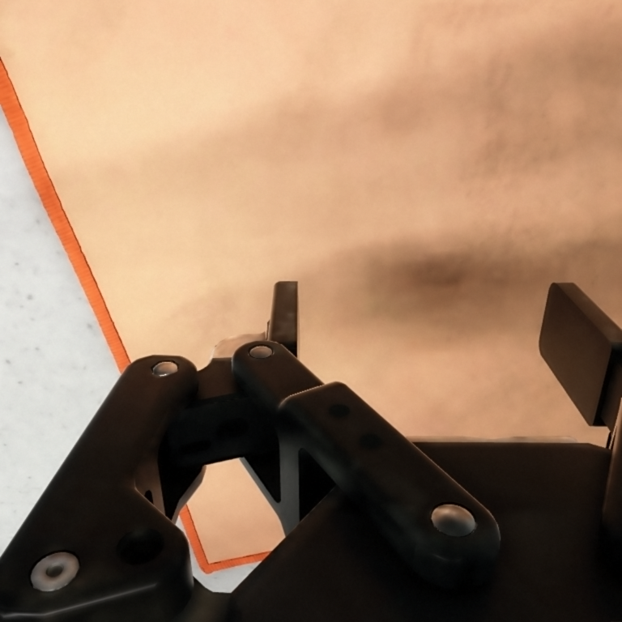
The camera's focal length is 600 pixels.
Does pixel <120, 288> lie beyond 440 millimeters of the camera?
Options: No | Yes
Answer: No
How far does pixel <595, 97> lie from the point of view of this shot?
Options: 335 millimeters | 186 millimeters
Answer: 186 millimeters
I need to know: is pixel <269, 465> nearer the camera than pixel <257, 125> is?
Options: No | Yes
Answer: Yes
Find the depth of pixel <48, 0>.
Options: 169 millimeters | 290 millimeters
Answer: 169 millimeters
Estimate the camera's range to pixel <222, 138>.
Options: 365 millimeters | 190 millimeters
Answer: 190 millimeters
what is distance of pixel <12, 69> to the camera
Options: 178 millimeters | 379 millimeters | 83 millimeters
Answer: 178 millimeters
Please compute the straight-line distance between pixel <120, 288> and pixel <222, 138>.
Options: 67 millimeters | 30 millimeters
Answer: 67 millimeters
